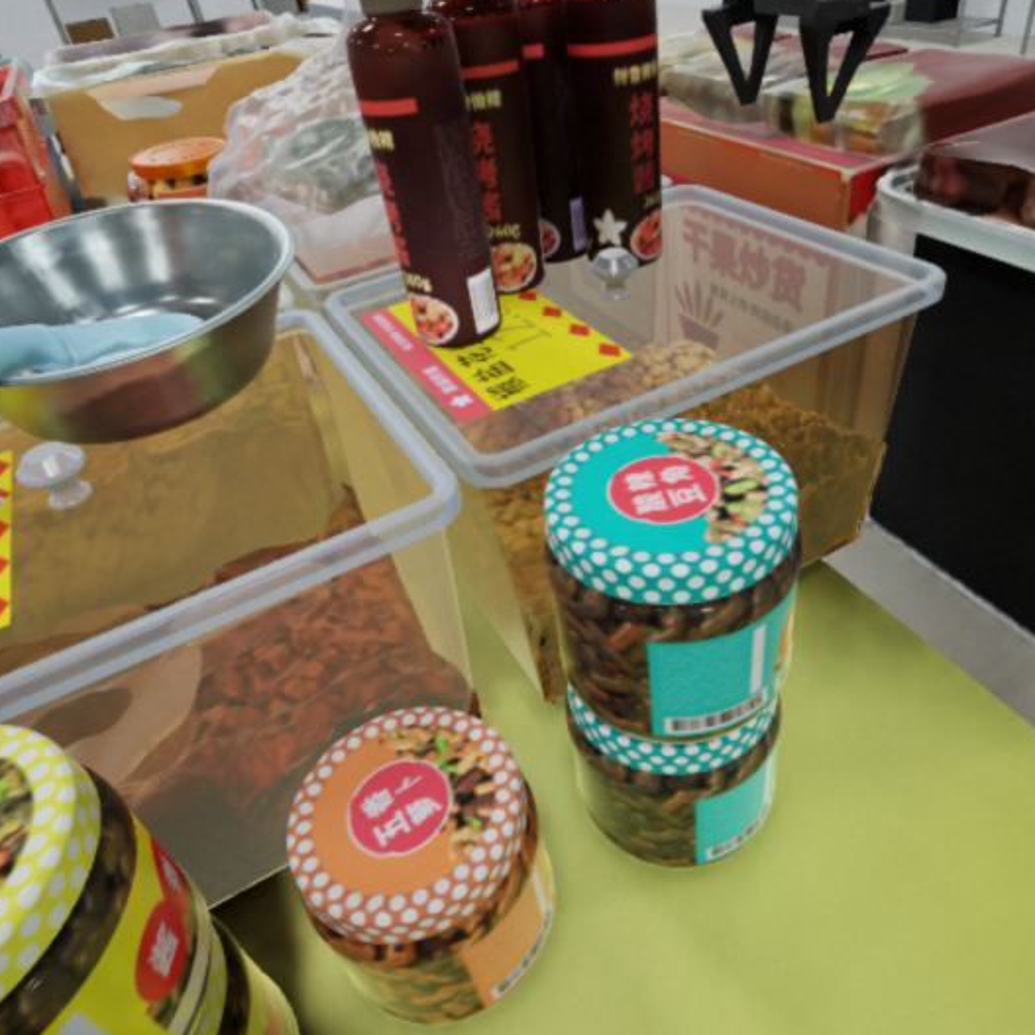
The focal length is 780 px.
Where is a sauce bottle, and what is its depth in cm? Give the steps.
Position in the image: (611, 138)
Endpoints: (573, 120), (659, 113)
Apparent size = √((659 - 573)² + (120 - 113)²) = 86 px
Physical size ≈ 4.9 cm
Distance from the camera = focal length × physical size / apparent size = 780 × 4.9 / 86 = 44.4 cm
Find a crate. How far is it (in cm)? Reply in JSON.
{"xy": [213, 48], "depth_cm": 133.0}
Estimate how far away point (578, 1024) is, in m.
0.339
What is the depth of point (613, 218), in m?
0.468
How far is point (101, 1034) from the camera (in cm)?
21.9
